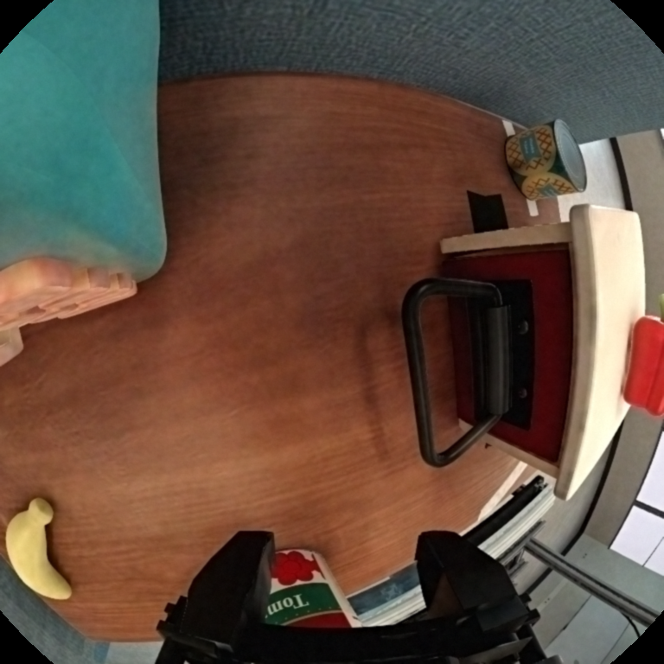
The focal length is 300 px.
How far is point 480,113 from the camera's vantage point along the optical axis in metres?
0.178

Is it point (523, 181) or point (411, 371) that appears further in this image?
point (523, 181)

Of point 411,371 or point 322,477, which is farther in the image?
point 322,477

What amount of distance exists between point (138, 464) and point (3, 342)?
0.091m

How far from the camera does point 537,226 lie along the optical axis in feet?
0.346

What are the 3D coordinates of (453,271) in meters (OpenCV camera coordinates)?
(0.073, -0.037, 0.167)

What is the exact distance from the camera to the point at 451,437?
0.657 feet

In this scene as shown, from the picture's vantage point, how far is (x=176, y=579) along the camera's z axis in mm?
133

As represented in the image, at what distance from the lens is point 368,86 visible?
0.465 ft

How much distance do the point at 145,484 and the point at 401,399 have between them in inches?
6.19

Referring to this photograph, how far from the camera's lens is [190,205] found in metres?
0.119

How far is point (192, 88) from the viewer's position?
0.106m

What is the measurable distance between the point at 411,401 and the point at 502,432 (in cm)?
6.3

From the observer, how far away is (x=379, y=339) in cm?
16.4

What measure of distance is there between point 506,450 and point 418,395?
8.6 centimetres

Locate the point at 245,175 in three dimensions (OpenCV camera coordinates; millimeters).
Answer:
(-41, -75, 126)

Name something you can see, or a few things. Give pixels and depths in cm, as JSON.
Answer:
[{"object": "banana", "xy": [42, 506], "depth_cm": 9.0}, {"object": "cream wooden box", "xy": [594, 379], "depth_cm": 9.1}]

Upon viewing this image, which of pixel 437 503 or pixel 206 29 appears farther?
pixel 437 503
